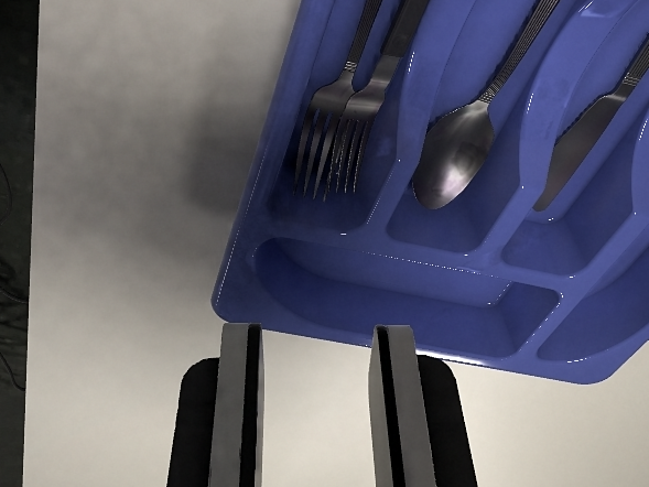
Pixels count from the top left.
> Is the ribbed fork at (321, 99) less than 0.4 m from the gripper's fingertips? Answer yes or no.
Yes.
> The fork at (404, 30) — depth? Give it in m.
About 0.318 m.
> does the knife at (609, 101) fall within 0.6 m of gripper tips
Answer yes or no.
Yes.
